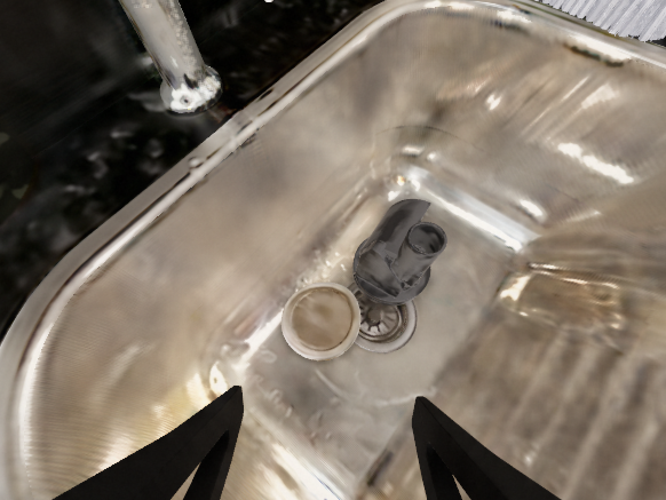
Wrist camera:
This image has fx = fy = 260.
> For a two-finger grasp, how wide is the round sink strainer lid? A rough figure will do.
Maybe 4 in.
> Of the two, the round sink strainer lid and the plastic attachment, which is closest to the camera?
It looks like the plastic attachment is nearer.
